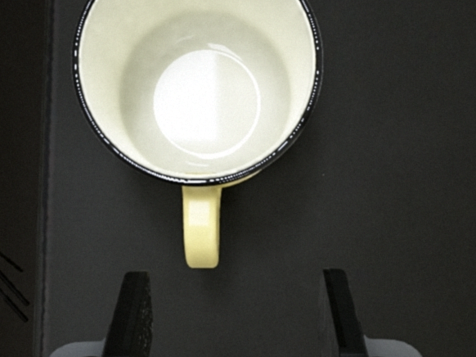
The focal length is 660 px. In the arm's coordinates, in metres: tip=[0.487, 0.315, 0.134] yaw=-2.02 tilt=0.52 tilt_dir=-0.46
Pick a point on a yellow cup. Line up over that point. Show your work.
Yellow cup: pixel (197, 15)
Going straight down, the gripper lands at: (234, 266)
Error right in the picture: about -0.018 m
Error up in the picture: about 0.122 m
Picture right, in the arm's axes = (cos(yaw), sin(yaw)) = (cos(-2.02), sin(-2.02)) = (-0.434, -0.901)
Picture up, in the arm's axes = (-sin(yaw), cos(yaw)) = (0.901, -0.434)
Move = error right * picture right + error up * picture up = -0.018 * (-0.434, -0.901) + 0.122 * (0.901, -0.434) = (0.118, -0.037) m
New position = tip + move = (0.487, 0.315) + (0.118, -0.037) = (0.605, 0.278) m
Length of the move = sqrt(0.118^2 + (-0.037)^2) = 0.124 m
Lined up to begin with (within 0.02 m)? 0.124 >= 0.02, so no
